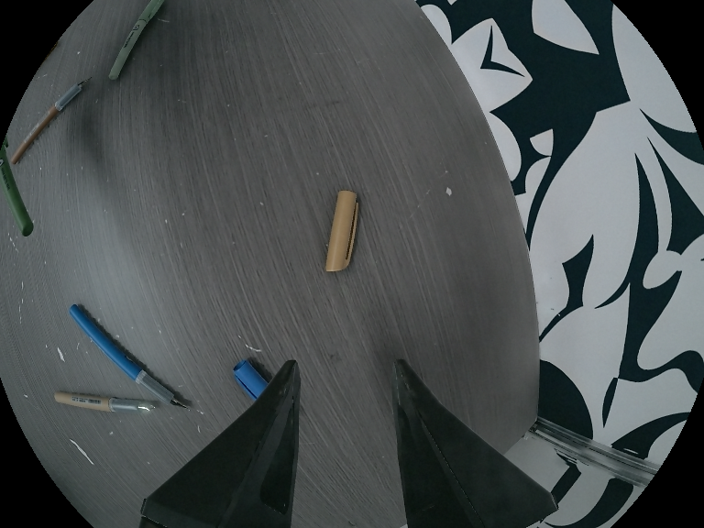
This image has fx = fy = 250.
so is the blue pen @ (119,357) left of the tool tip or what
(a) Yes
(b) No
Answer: a
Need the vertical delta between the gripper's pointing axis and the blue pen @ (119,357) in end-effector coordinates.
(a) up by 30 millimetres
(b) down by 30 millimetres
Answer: b
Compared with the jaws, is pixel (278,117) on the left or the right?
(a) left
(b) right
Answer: a
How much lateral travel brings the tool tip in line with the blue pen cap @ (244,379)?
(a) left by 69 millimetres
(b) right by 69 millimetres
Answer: a
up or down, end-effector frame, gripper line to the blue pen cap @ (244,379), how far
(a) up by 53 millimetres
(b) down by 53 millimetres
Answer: b
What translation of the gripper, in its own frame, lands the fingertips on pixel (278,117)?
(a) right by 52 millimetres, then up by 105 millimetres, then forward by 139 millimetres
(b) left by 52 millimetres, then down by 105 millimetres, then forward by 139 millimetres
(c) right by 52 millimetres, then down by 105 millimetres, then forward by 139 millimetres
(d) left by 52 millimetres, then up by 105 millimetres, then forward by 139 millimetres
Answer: d
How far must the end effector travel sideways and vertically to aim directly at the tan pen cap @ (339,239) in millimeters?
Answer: Left by 4 millimetres, then up by 19 millimetres.
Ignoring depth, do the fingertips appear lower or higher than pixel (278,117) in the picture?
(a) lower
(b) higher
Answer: a
